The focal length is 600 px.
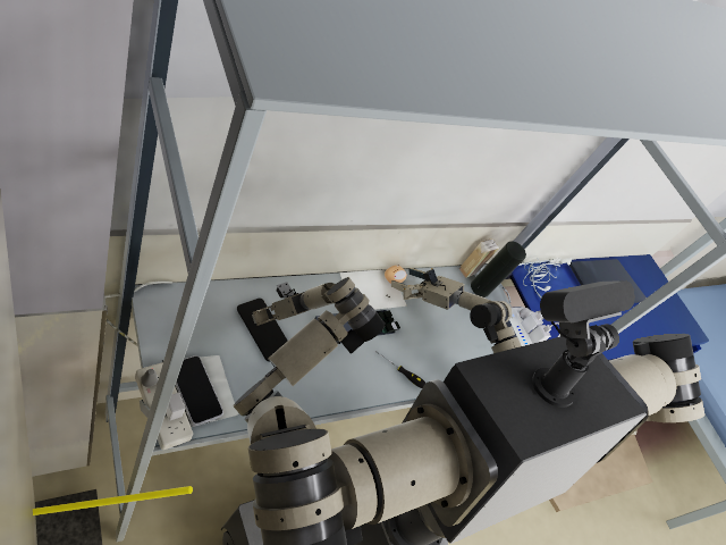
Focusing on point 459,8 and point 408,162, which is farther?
point 408,162

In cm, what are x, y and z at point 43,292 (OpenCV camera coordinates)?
(-55.3, 3.4, 104.0)

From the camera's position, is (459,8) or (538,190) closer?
(459,8)

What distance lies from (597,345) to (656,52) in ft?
1.557

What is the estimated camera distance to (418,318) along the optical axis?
1.663 meters

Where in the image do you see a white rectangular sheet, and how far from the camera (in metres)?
[219, 382], 1.334 metres

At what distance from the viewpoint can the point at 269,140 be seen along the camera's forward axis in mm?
1169

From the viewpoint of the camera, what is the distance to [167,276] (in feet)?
4.630

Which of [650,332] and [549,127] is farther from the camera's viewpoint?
[650,332]

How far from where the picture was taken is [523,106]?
26.96 inches

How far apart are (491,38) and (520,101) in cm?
11.9

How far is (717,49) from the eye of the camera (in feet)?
3.502

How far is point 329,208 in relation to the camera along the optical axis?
1411 mm

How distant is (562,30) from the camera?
0.852m

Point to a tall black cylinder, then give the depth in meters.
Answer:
(489, 275), 1.736 meters

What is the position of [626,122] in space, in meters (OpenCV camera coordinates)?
(0.335, -0.191, 0.762)

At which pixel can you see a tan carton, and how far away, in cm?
[488,245], 174.5 cm

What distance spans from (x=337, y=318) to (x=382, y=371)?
42.3 centimetres

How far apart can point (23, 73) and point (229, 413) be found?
0.819m

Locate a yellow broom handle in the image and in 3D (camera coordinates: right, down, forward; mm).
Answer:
[169,492], at (-387, 439, 1201)

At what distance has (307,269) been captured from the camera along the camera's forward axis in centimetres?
158.8
